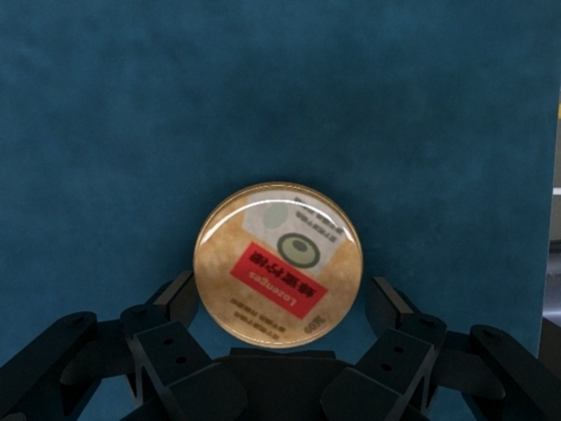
I'd like to know which is nearer the camera: the spot at pixel (x=91, y=289) or the spot at pixel (x=243, y=30).

the spot at pixel (x=243, y=30)

Can you tell how far the spot at pixel (x=508, y=241) is from the camera in cm? No need to be exact. Write numbers in words.

fifteen centimetres

How far away from the viewer does the spot at pixel (x=531, y=295) sit in cm? No need to be exact. Write numbers in words.

sixteen centimetres

So how far away from us is the spot at pixel (x=233, y=135) in this picture in cm? No need to be exact. Write numbers in words.

fourteen centimetres

How far off is the spot at pixel (x=476, y=154) from whoever took this picture in cm? No need to be exact. Write numbers in words.

fourteen centimetres

